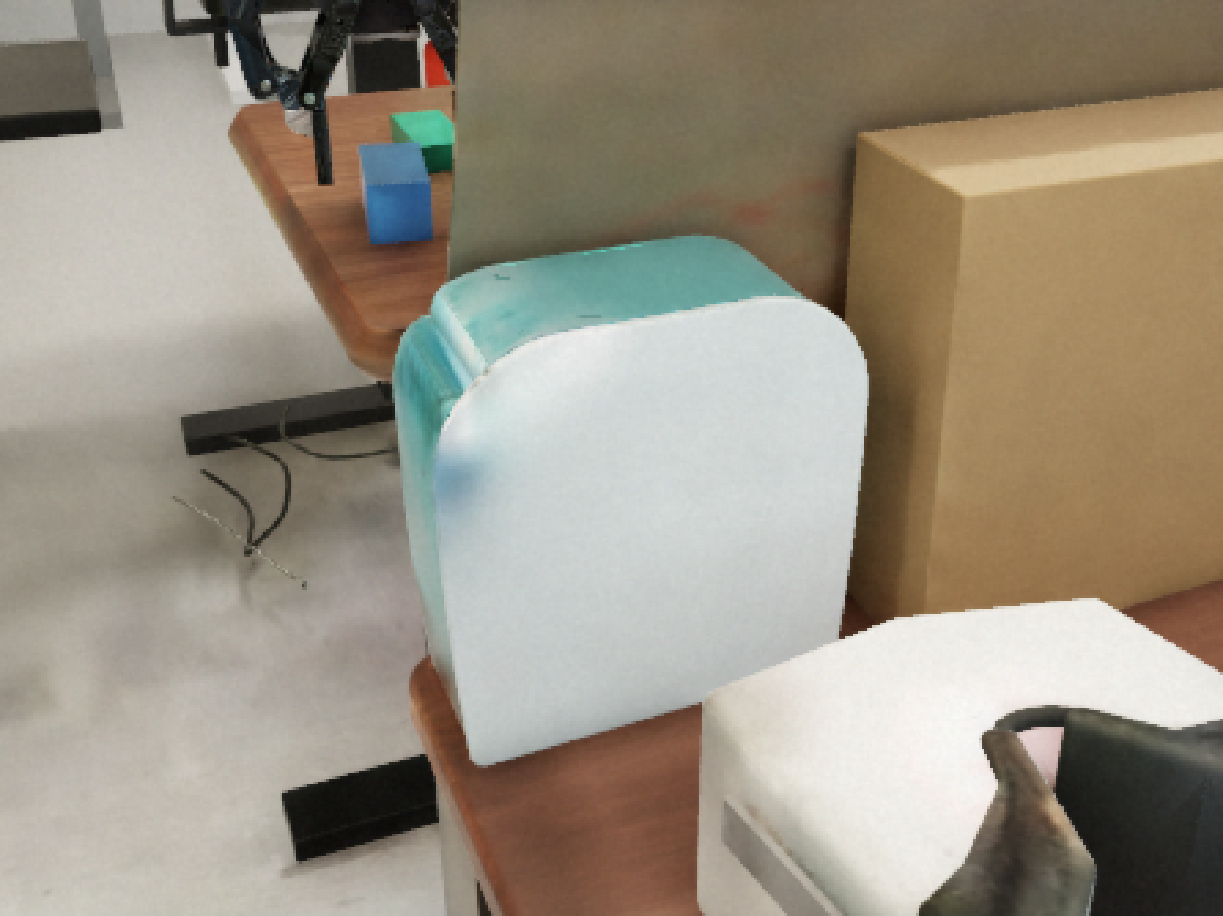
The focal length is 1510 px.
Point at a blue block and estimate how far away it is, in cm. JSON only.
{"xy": [385, 193], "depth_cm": 68.9}
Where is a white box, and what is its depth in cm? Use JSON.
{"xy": [870, 761], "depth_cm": 46.0}
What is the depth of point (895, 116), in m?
0.633
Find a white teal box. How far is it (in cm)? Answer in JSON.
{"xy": [678, 462], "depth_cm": 56.9}
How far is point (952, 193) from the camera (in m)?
0.565
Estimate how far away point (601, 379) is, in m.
0.538
